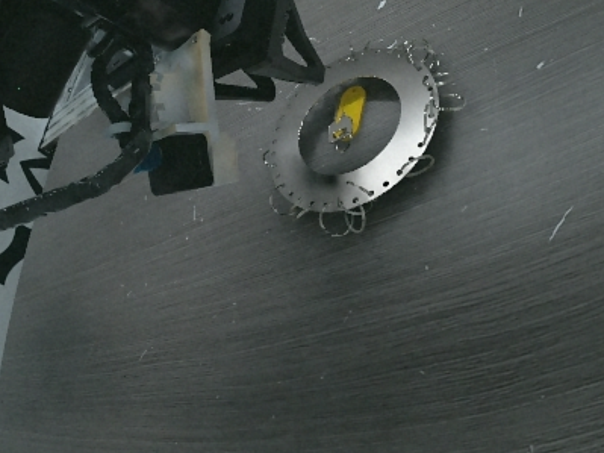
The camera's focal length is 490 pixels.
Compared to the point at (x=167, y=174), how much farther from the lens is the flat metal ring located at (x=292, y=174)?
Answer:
Looks like 96 mm.
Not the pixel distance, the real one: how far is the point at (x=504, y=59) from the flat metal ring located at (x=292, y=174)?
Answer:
Just about 175 mm.
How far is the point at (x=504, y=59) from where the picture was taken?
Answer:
313 mm or so.
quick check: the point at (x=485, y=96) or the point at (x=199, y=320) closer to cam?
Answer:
Pretty sure it's the point at (x=485, y=96).
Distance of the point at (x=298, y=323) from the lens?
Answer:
The depth is 330 mm.
